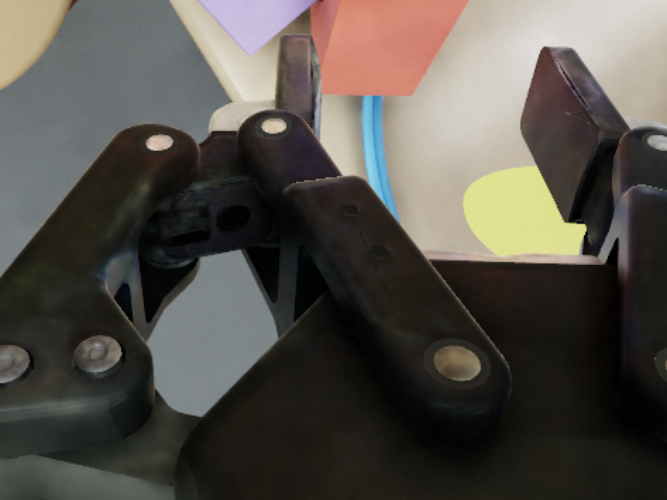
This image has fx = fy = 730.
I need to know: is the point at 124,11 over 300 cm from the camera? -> No.
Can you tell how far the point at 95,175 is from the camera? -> 10 cm.
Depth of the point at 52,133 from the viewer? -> 135 cm.
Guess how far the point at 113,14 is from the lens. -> 124 cm.
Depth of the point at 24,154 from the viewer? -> 137 cm.
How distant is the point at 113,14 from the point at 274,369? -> 128 cm.
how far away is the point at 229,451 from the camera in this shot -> 8 cm.
